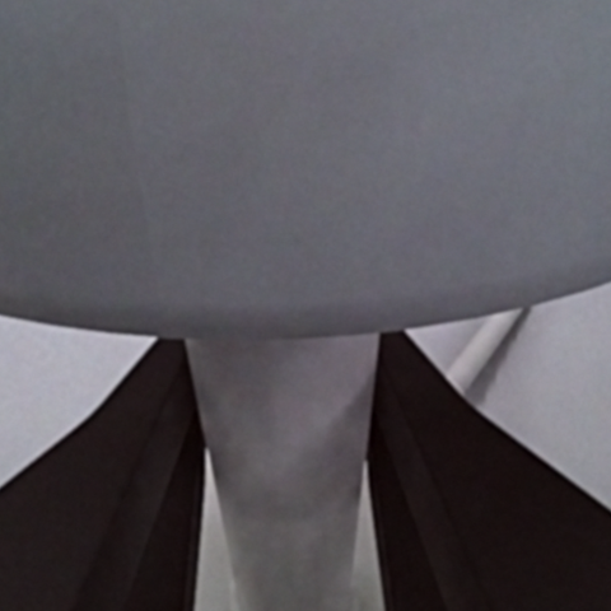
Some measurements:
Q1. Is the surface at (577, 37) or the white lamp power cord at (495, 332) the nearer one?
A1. The surface at (577, 37)

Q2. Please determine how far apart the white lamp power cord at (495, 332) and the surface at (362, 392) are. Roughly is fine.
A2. 0.14 metres

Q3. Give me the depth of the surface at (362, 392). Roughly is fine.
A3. 0.10 metres

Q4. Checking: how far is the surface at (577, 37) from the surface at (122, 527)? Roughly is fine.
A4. 0.06 metres

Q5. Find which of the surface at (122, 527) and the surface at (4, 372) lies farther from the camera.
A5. The surface at (4, 372)

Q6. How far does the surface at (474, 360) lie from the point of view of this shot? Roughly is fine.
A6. 0.21 metres

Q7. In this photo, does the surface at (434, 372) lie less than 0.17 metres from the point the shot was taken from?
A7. Yes

